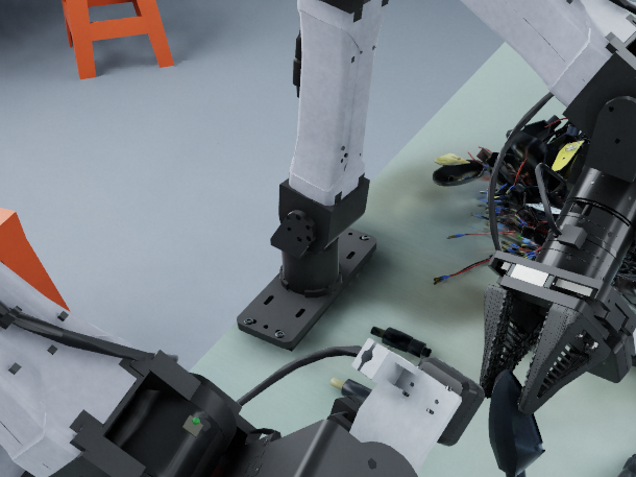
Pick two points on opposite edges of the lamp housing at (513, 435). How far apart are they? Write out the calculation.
Physical size ≈ 7.4 cm
Endpoints: (495, 378), (525, 469)
Size in pixels = √((525 − 495)² + (469 − 378)²) = 96 px
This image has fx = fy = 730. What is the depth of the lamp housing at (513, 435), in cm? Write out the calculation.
Distance from the camera = focal length × physical size / size in pixels = 730 × 7.4 / 96 = 56.3 cm
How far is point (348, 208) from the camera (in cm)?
71.4
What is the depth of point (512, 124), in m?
1.128
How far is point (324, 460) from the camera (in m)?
0.315
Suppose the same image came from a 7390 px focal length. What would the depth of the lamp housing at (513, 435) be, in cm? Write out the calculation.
Distance from the camera = focal length × physical size / size in pixels = 7390 × 7.4 / 96 = 569.6 cm
